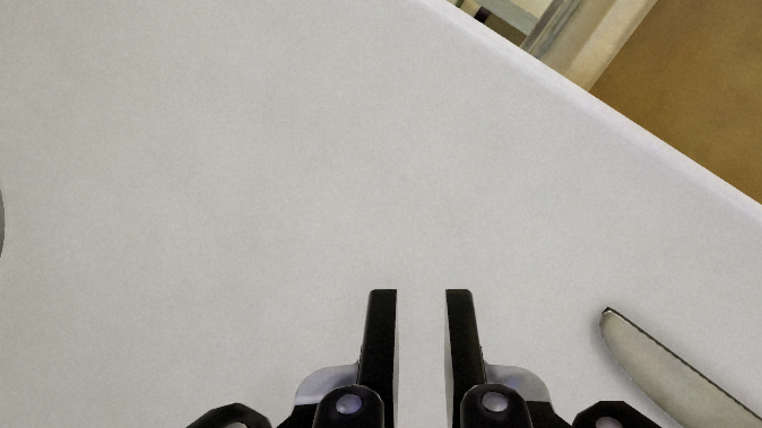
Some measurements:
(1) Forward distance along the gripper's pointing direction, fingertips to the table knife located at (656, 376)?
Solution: 37 millimeters
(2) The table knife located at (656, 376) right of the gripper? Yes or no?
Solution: yes
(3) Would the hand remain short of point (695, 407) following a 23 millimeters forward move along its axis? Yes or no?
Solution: yes
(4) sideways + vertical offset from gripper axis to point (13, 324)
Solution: 135 millimeters left / 31 millimeters down
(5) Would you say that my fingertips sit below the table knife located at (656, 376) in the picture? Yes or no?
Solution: no
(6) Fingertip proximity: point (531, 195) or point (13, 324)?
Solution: point (531, 195)
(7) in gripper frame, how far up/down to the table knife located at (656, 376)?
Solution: 44 millimeters down
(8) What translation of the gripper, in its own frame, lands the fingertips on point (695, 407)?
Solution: 90 millimeters right / 55 millimeters down / 36 millimeters forward
